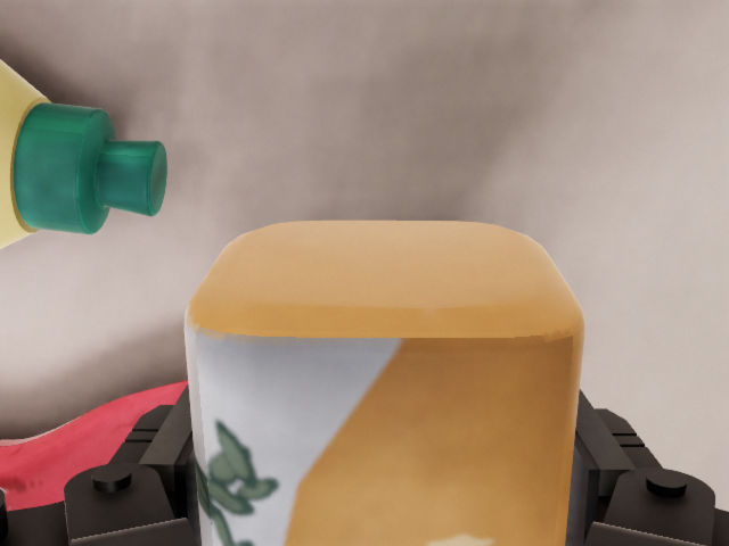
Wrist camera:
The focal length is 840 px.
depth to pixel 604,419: 5.6 inches.
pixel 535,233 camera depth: 8.5 inches.
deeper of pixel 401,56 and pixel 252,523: Pixel 401,56.
